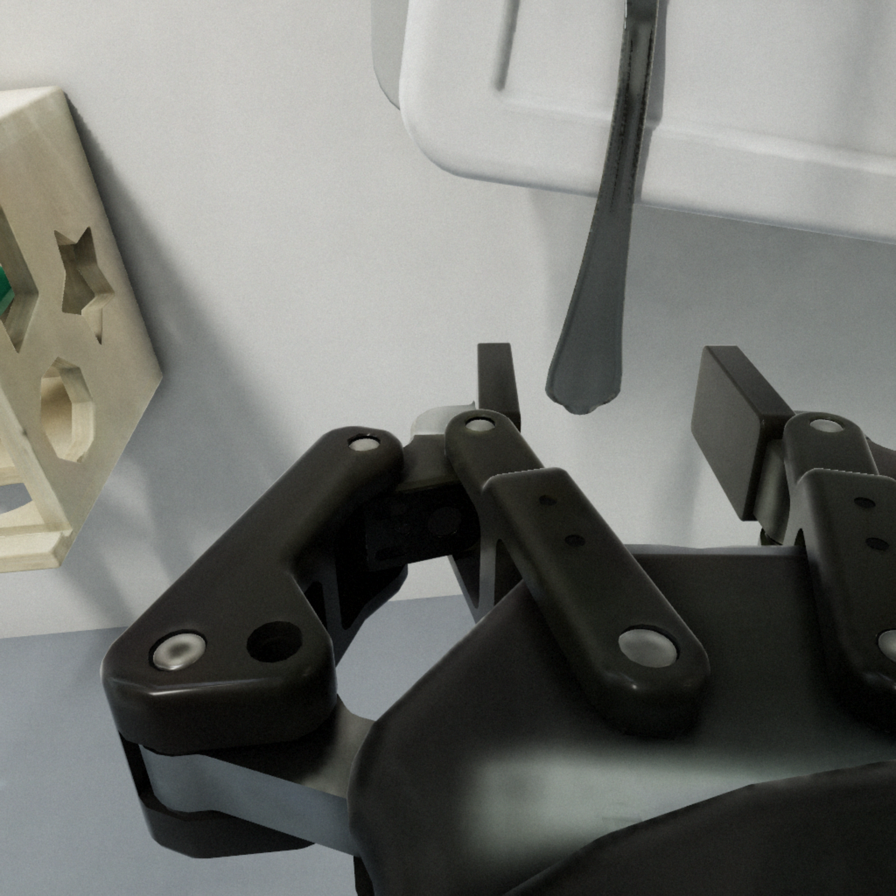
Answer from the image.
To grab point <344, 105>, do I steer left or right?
Left.
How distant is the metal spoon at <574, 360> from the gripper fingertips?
Roughly 8.7 centimetres.
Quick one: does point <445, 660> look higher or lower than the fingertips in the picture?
Lower.
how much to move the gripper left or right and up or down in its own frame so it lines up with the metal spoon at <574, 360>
Right: 0.7 centimetres / down: 2.8 centimetres.
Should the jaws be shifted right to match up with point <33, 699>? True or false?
False.
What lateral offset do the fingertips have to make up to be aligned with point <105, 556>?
Left: 24.7 centimetres.
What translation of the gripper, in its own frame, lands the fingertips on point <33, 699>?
Left: 28.7 centimetres / down: 28.5 centimetres / forward: 17.0 centimetres.
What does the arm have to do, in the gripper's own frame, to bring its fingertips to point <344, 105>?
Left: 8.2 centimetres / up: 4.2 centimetres / forward: 19.8 centimetres.
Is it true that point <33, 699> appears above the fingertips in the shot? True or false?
False.
